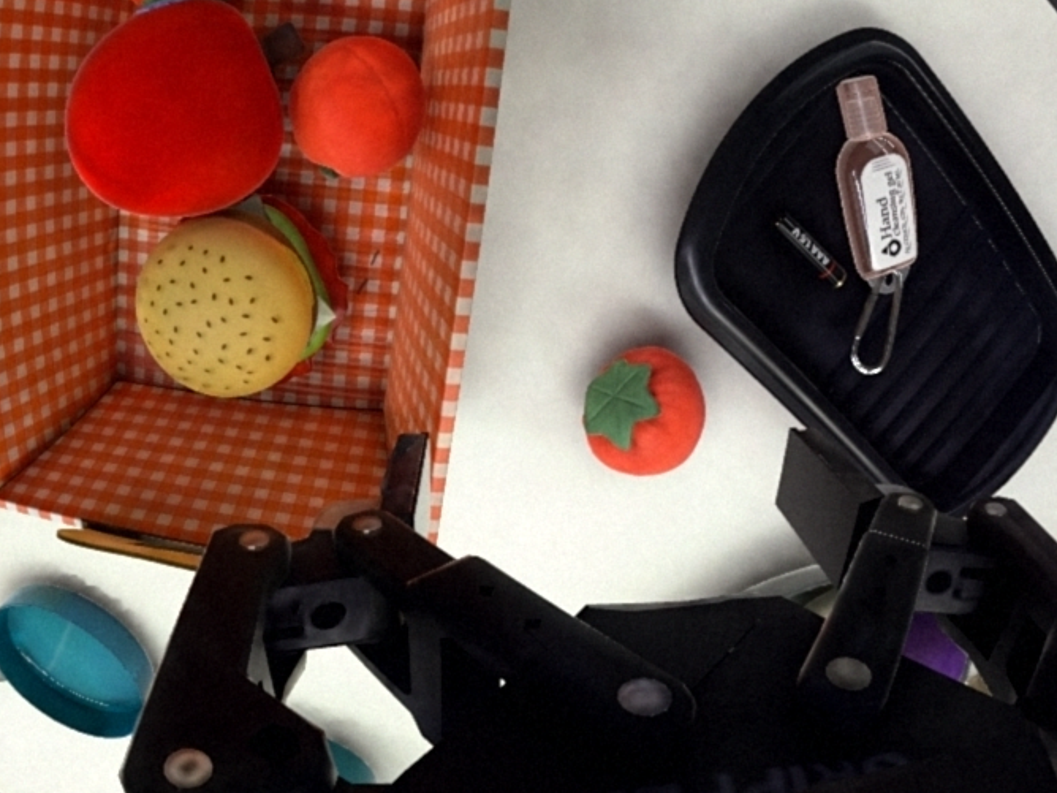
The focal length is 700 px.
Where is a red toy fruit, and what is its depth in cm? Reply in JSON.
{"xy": [660, 418], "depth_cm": 26.0}
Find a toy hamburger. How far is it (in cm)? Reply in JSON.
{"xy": [249, 274], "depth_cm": 22.3}
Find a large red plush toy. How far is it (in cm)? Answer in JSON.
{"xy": [189, 92], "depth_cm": 19.6}
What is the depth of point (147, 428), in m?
0.271
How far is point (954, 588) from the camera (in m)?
0.101
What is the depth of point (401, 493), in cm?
12.6
